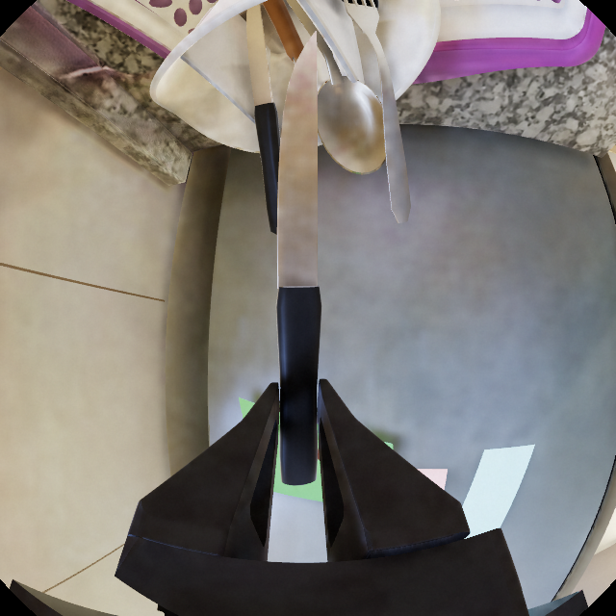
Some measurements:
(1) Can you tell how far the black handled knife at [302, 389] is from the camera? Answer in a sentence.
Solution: The depth of the black handled knife at [302, 389] is 102 millimetres.
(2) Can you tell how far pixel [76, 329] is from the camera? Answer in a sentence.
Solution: The depth of pixel [76, 329] is 204 millimetres.
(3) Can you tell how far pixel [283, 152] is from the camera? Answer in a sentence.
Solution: The depth of pixel [283, 152] is 85 millimetres.
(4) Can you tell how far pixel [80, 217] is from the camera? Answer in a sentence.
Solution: The depth of pixel [80, 217] is 200 millimetres.
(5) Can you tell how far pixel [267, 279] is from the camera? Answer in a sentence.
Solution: The depth of pixel [267, 279] is 290 millimetres.
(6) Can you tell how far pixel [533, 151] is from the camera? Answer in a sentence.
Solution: The depth of pixel [533, 151] is 235 millimetres.
